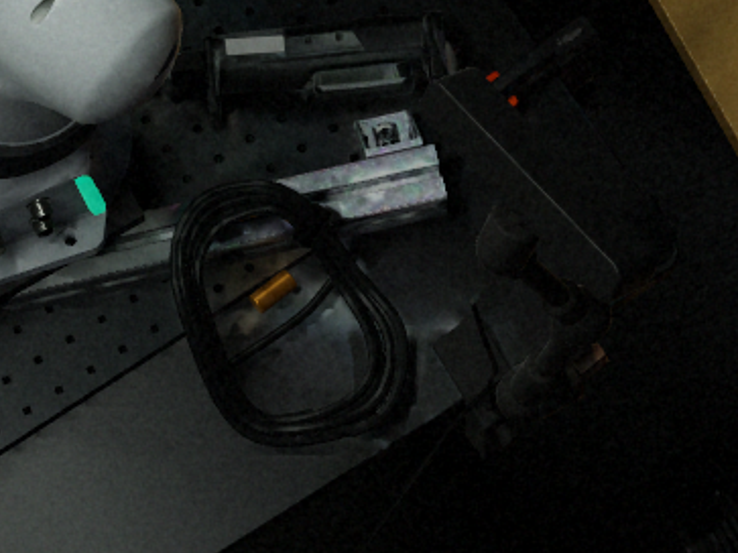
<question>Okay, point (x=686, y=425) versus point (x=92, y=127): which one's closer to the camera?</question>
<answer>Point (x=92, y=127).</answer>
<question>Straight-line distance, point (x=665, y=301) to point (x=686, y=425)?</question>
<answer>0.11m.</answer>
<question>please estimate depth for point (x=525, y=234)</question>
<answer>3.31m.</answer>
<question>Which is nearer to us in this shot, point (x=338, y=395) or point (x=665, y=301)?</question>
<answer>Point (x=338, y=395).</answer>
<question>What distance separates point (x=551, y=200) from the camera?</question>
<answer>3.26m.</answer>
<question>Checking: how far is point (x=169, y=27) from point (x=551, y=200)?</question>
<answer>0.27m.</answer>
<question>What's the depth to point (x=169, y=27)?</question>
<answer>3.36m.</answer>
